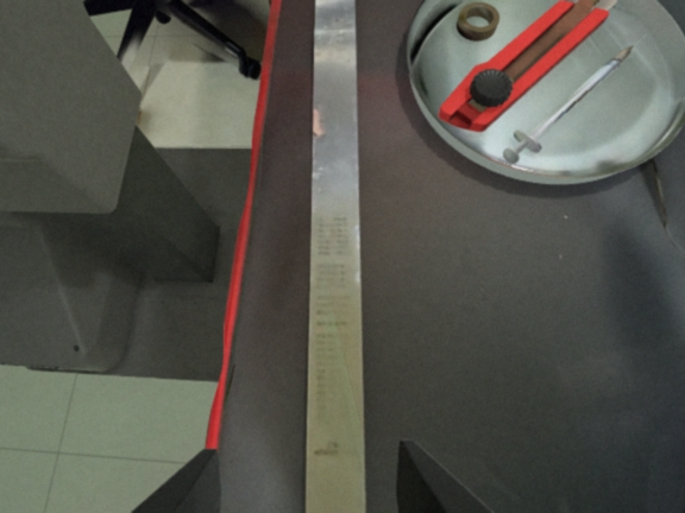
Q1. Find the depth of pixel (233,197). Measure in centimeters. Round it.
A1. 86 cm.

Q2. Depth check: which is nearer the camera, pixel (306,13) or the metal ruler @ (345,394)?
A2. The metal ruler @ (345,394).

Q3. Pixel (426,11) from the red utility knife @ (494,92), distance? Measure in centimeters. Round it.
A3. 8 cm.

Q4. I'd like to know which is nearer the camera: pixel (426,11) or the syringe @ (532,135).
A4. The syringe @ (532,135).

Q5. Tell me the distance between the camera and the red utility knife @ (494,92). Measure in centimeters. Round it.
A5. 22 cm.

